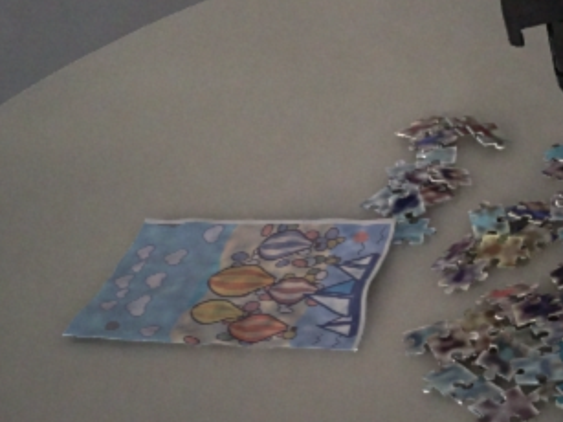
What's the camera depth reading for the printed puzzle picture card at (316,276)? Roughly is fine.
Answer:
27 inches
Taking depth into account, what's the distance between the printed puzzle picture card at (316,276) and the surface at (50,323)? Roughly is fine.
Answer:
5 inches
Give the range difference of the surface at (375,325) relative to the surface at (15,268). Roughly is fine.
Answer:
-4 inches
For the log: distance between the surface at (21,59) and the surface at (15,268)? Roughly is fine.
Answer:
18 inches
